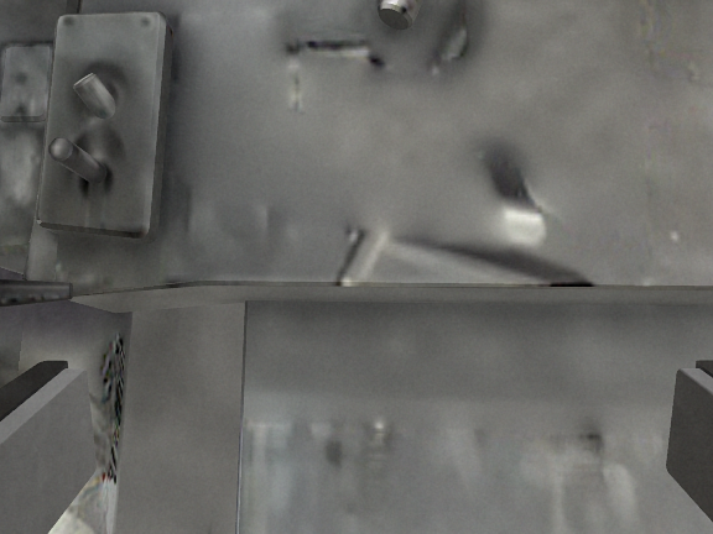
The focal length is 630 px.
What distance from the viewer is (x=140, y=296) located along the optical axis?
20.4 centimetres

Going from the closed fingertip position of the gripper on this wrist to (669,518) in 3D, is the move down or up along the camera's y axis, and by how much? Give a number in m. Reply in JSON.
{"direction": "down", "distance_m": 0.063}

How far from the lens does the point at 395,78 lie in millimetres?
204

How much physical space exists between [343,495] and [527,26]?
0.17 meters

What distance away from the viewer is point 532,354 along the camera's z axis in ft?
0.74

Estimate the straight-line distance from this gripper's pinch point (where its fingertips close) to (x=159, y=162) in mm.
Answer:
124

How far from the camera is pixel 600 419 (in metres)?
0.22

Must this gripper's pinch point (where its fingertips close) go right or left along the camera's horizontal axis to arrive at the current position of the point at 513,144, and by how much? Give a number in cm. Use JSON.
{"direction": "right", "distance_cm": 4.5}

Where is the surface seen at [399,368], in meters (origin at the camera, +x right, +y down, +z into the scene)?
(0.015, 0.036, 0.225)

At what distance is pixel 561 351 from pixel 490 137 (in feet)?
0.27

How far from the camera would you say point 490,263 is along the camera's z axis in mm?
193

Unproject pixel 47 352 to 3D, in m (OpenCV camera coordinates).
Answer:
(-0.138, 0.038, 0.283)

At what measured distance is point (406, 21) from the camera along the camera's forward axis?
198 millimetres

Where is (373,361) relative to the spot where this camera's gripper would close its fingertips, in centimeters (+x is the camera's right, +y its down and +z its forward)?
(0.2, 1.0, 12.7)

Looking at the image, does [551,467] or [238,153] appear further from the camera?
[551,467]

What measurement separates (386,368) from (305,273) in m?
0.05

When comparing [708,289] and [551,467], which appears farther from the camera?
[551,467]

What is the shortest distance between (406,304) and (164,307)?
8.9 cm

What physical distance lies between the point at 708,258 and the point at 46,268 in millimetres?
202

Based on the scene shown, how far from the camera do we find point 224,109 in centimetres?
20.3

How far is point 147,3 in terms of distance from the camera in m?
0.21

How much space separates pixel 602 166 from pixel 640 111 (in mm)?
22

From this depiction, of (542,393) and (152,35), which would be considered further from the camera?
(542,393)

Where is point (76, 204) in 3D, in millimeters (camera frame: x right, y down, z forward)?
(-81, -18, 183)

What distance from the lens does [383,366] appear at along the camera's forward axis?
0.740 feet
